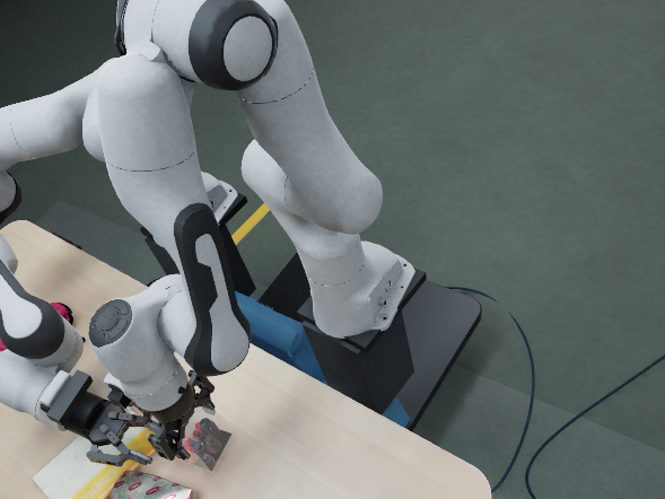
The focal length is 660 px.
the point at (220, 292) depth (from camera) - 85.2 cm
Distance (the point at (124, 370), the point at (269, 301)) - 111.9 cm
the point at (36, 285) depth (from camera) - 154.6 cm
measured depth of the point at (89, 379) - 110.6 cm
the point at (269, 301) range from camera - 200.3 cm
the point at (347, 371) depth - 134.0 cm
